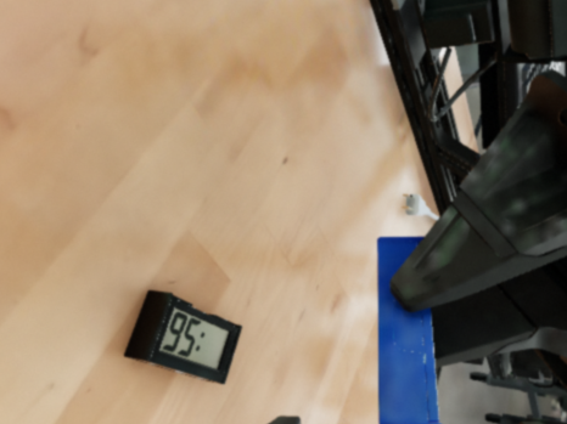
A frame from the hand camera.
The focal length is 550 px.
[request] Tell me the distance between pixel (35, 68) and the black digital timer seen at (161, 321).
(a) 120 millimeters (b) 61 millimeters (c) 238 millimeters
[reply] a
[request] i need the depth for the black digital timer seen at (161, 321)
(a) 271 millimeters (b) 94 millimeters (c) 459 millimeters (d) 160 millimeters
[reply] a
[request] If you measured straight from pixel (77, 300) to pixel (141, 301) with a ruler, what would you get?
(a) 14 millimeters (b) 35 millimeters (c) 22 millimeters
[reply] b
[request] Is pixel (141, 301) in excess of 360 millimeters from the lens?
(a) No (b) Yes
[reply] a
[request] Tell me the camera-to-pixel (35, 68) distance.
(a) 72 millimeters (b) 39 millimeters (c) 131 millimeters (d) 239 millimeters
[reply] d
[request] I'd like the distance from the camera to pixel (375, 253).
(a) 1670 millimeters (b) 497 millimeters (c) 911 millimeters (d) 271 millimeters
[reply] b
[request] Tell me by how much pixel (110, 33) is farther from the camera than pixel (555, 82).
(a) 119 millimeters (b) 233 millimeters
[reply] a
